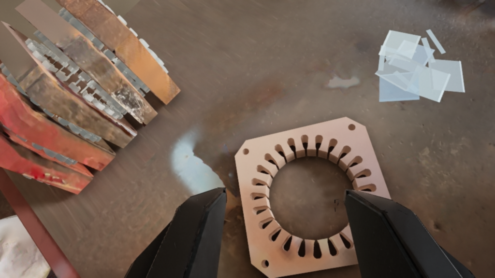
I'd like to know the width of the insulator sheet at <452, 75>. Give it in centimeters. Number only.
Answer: 3.2
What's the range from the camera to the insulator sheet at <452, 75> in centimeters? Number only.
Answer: 29.4
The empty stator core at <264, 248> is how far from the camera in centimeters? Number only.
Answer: 25.6
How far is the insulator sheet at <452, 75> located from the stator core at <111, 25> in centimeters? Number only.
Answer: 32.6
